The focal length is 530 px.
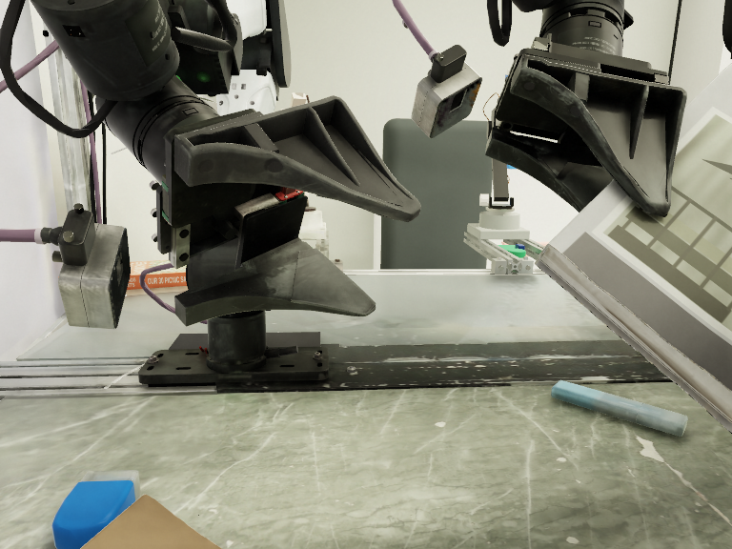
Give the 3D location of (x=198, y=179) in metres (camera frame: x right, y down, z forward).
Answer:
(-0.079, -0.045, 0.249)

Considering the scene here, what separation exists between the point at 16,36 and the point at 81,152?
0.159 meters

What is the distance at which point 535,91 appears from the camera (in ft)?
1.081

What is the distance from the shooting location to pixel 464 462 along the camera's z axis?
432 mm

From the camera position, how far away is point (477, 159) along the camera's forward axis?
5.847ft

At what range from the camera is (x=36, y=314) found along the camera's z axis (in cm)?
72.6

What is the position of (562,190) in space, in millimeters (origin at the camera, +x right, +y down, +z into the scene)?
(137, -59, 367)

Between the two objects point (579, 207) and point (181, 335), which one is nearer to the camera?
point (579, 207)

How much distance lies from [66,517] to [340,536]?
0.568 feet

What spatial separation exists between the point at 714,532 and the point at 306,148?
1.208ft

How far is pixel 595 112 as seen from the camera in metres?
0.329

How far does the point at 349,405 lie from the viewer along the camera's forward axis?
523mm

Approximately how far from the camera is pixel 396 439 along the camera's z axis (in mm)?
464

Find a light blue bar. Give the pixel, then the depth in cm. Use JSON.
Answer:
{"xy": [562, 387], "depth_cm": 53.8}

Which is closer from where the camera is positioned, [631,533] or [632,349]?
[631,533]

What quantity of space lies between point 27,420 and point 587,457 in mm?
499

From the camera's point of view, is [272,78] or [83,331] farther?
[83,331]

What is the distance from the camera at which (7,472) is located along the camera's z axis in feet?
1.351
